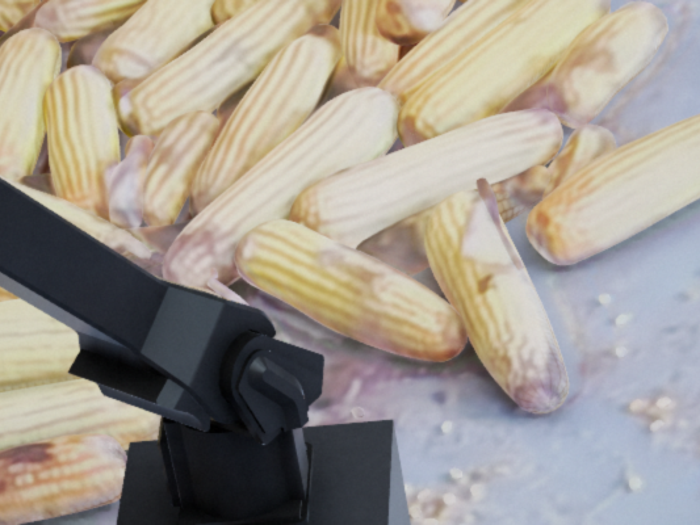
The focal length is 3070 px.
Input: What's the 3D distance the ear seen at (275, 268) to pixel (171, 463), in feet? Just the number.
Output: 1.3
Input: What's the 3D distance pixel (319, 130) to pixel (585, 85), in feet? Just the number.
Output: 0.6
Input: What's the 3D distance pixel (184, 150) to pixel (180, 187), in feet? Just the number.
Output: 0.1
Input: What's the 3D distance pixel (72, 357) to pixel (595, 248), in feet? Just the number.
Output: 1.1
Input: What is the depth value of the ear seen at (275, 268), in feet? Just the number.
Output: 6.2
